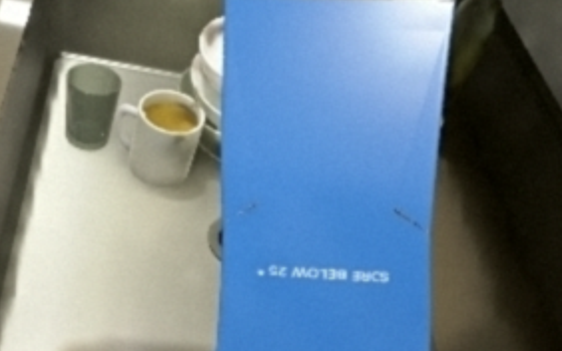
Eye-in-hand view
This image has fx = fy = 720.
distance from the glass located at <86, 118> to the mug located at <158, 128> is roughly 104 millimeters
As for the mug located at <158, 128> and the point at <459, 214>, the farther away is the mug located at <158, 128>.
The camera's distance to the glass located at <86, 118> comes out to 945 millimeters.
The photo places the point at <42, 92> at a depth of 1049 millimeters.
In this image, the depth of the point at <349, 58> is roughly 171 millimeters.
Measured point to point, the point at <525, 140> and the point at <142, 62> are 630 millimeters apart.
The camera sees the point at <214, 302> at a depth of 855 millimeters.
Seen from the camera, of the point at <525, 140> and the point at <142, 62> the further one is the point at <142, 62>.
